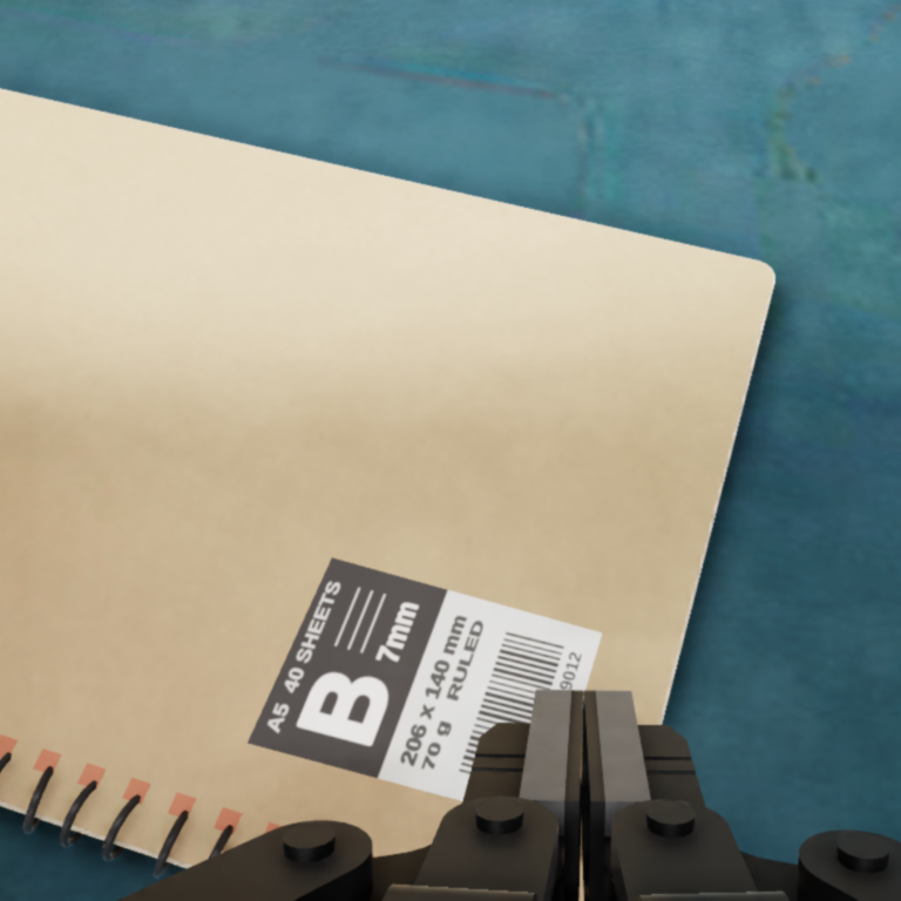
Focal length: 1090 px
Tell me whether the spot at 228,657 is left or right of the end effector.
Horizontally, the spot at 228,657 is offset from the gripper to the left.
If the gripper moves 5 in in the direction it points, is it still short of the spot at 228,657, or not? (Y/N)
N
Is the spot at 128,759 leftwards compared to the claw? (Y/N)
Y
Forward distance along the approach axis, fingertips to the spot at 128,759?
Projected onto the approach axis, the distance from the fingertips to the spot at 128,759 comes to 1.4 in.
